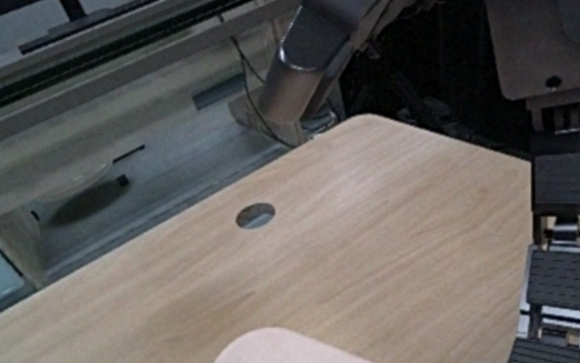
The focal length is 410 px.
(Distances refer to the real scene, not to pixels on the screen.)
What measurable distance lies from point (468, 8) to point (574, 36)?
55.81 inches

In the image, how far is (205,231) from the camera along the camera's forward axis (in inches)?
18.80

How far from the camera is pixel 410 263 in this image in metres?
0.368

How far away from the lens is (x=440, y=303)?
32.6 cm

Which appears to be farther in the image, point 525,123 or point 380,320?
point 525,123

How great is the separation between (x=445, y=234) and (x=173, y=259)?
0.933 feet

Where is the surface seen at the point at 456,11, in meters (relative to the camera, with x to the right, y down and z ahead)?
(0.535, -0.546, 1.457)

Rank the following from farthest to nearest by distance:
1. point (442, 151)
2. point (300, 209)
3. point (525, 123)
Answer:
point (525, 123) > point (442, 151) > point (300, 209)

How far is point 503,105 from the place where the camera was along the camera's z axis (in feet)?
4.562

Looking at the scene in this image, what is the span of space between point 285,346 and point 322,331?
218 mm

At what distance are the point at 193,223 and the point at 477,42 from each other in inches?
49.64

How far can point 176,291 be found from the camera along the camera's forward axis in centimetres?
40.2

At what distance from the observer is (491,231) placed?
379mm

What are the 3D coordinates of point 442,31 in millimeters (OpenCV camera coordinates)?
(531, -521, 1568)

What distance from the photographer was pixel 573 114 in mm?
189

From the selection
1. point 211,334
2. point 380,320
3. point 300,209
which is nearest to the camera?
point 380,320

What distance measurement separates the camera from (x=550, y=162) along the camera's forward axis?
0.190 m

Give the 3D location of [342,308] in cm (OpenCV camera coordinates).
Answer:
(4.3, 10.9, 34.2)

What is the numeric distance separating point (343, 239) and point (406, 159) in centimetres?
15.1

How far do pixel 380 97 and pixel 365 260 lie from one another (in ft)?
3.768

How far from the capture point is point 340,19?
11.8 cm
